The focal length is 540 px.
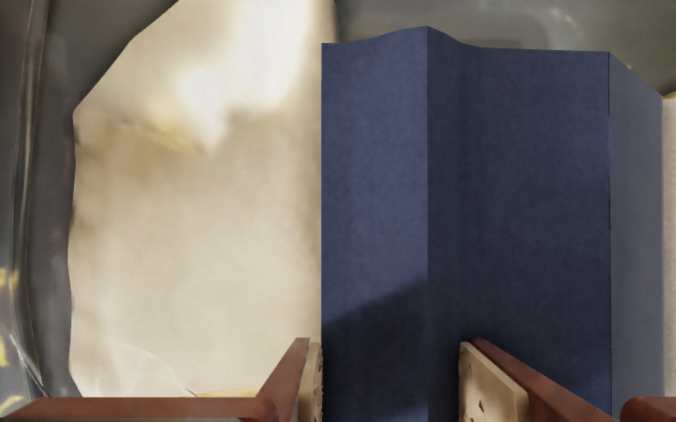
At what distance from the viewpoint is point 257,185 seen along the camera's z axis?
0.205 metres

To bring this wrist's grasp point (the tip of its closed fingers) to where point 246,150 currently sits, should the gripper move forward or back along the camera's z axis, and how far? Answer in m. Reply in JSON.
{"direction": "forward", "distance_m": 0.085}

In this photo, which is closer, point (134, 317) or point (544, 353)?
point (544, 353)

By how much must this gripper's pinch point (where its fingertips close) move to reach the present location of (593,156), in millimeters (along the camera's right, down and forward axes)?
(48, -53, 6)

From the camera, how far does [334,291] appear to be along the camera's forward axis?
12.0cm

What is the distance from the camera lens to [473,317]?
4.78 inches

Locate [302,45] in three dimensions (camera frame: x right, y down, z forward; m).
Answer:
(-0.014, -0.065, 0.213)

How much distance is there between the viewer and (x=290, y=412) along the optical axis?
7.2 cm

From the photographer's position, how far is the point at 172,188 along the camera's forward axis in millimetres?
207

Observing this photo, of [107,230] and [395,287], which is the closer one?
[395,287]

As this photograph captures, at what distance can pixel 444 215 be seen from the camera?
0.373 feet

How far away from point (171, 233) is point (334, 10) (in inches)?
4.27

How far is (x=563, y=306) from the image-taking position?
125 millimetres

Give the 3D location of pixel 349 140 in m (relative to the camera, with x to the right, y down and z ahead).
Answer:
(0.002, -0.016, 0.120)

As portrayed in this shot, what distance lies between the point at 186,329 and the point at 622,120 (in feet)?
0.531

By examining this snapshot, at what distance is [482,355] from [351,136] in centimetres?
5.3

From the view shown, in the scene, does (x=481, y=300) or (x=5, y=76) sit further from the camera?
(x=5, y=76)

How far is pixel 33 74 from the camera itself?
21.4 cm

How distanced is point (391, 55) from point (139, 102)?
13.1 cm

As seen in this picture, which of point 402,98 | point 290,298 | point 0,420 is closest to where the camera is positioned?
point 0,420

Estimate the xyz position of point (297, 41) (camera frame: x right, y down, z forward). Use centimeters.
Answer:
(-1.6, -6.6, 21.3)

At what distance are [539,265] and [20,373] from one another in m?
0.205

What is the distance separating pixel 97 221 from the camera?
0.688 feet

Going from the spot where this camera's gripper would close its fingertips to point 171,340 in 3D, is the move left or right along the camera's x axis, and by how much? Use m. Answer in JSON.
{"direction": "left", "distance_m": 0.075}

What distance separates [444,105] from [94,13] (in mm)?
173

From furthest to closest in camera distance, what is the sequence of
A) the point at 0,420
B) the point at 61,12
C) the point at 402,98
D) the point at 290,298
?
the point at 61,12
the point at 290,298
the point at 402,98
the point at 0,420

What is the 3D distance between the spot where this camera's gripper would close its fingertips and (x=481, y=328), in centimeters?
2.5
